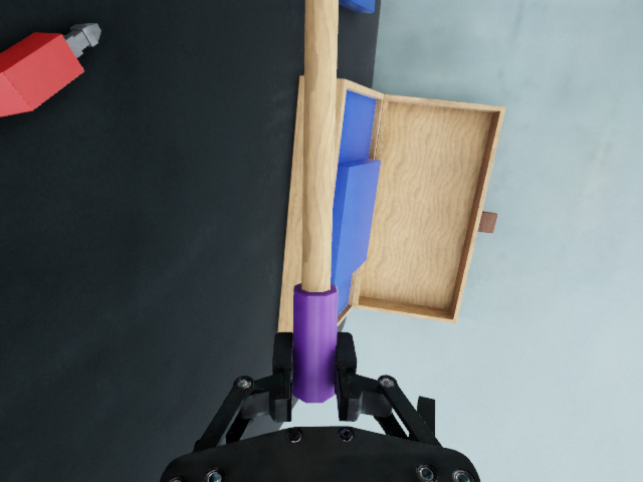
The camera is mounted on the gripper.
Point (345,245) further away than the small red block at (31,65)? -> yes
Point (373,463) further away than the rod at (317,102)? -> no
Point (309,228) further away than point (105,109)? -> no
